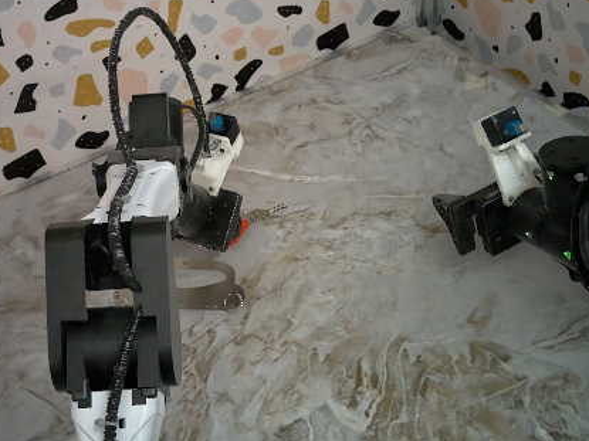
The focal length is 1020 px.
Q1. How far back from the lens is the grey key holder seen at x=224, y=297?
(a) 1144 mm
(b) 1837 mm
A1. a

Q2. Quick one: the surface at x=67, y=389 or the surface at x=574, y=53, which is farther out from the camera?
(a) the surface at x=574, y=53
(b) the surface at x=67, y=389
A2. a

Q3. Along the viewing direction, how far away is the surface at x=27, y=254?
(a) 2598 mm
(b) 5556 mm
(c) 1215 mm
(d) 11880 mm
A3. c

Q4. What's the distance to the surface at x=24, y=60 from the camera position?
(a) 659 mm
(b) 1263 mm
A4. b

